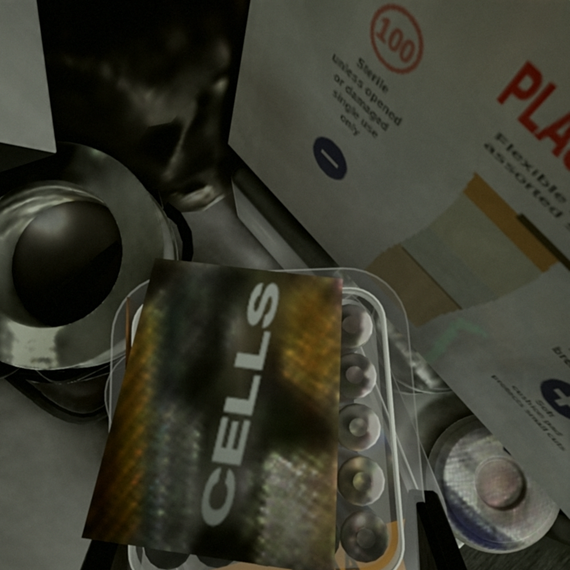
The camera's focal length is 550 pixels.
How far must the jaws travel forward to reach the level of point (497, 392) (m)?
Answer:
about 0.015 metres
how far to strafe and how far to raise or lower to aim at point (129, 272)
Measure in m.
Answer:
0.037 metres to the left, then 0.050 metres up
Determine the vertical component, in the gripper camera image, of point (483, 299)'s offset from the gripper's pointing line. Measure in m.
Answer:
0.052 metres up
To grab point (497, 392), do I steer left or right?
Answer:
right
What forward distance along the gripper's axis separates the fingertips from point (129, 272) (m)?
Answer:
about 0.031 metres
Based on this wrist cam shot, is point (483, 299) left of where the TCP is now? Answer yes or no.
Answer:
no
